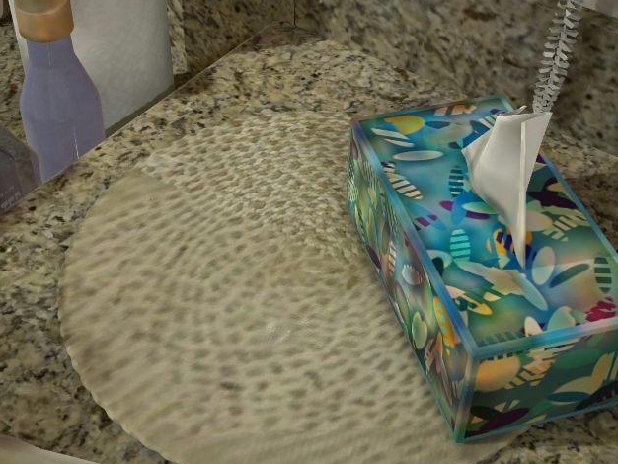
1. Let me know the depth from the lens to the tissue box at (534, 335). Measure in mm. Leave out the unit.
569
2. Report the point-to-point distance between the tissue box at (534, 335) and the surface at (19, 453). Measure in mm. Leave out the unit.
314
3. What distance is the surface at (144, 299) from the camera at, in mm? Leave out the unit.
701
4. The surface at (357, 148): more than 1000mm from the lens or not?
Nope.
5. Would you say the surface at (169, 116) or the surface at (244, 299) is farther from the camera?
surface at (169, 116)
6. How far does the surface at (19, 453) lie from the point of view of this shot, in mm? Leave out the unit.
359
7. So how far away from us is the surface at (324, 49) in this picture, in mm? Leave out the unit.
939
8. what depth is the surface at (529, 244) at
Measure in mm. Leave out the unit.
622
